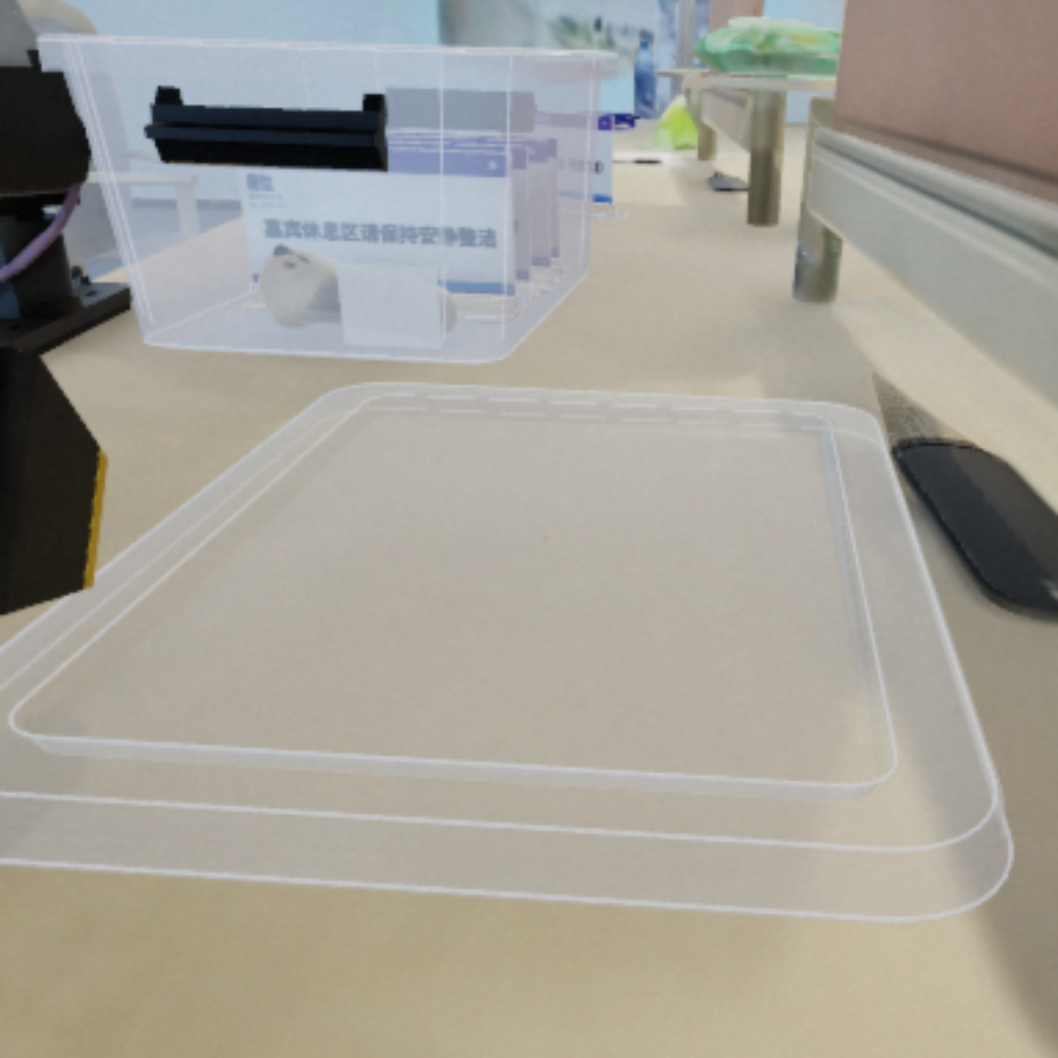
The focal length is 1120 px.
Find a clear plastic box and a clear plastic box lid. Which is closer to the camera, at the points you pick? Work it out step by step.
Clear plastic box: at (264, 181), depth ≈ 66.1 cm
Clear plastic box lid: at (685, 566), depth ≈ 41.6 cm
Compare the depths: 41.6 < 66.1
Closer: clear plastic box lid
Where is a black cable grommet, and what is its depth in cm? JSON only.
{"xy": [1003, 524], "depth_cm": 48.2}
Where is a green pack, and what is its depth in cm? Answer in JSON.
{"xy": [799, 56], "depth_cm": 117.8}
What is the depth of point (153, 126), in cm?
62.0
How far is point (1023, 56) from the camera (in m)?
0.446
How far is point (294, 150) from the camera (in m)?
0.626
